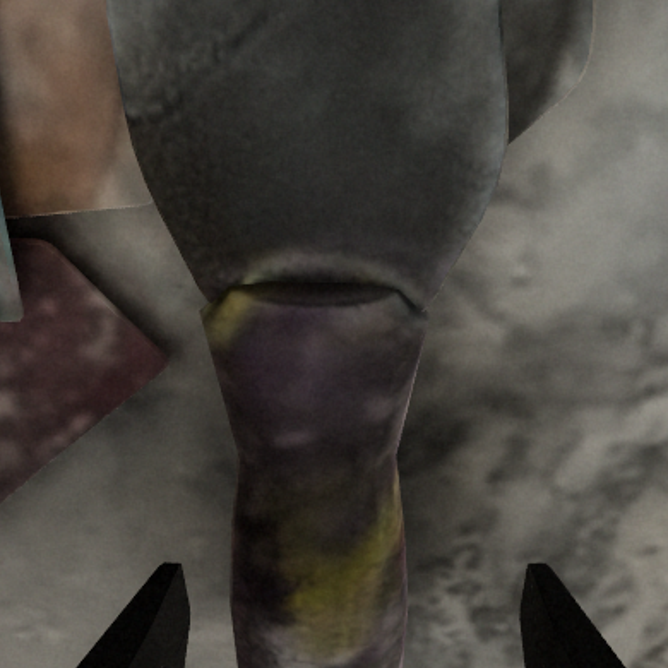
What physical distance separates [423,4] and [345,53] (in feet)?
0.039

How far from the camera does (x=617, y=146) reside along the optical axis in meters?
0.118

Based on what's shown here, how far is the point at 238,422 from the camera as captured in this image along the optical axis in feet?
0.414

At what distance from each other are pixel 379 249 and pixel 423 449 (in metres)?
0.050

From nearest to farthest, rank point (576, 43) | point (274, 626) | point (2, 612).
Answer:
1. point (576, 43)
2. point (274, 626)
3. point (2, 612)

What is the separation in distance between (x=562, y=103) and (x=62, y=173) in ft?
0.255

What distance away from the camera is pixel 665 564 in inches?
6.37

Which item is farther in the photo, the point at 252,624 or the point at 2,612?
the point at 2,612

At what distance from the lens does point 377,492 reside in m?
0.132

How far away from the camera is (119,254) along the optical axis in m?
0.131

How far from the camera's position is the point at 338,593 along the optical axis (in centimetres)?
13.9

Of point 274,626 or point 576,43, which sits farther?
point 274,626

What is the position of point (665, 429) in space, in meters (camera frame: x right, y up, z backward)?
(0.063, -0.018, -0.145)

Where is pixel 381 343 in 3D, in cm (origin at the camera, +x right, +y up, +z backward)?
(0.7, -0.1, -11.4)

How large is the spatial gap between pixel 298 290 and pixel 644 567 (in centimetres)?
10.2

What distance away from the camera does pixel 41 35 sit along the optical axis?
0.110 m

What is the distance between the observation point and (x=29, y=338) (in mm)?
133

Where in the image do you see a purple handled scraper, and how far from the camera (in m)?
(295, 131), 0.106 m
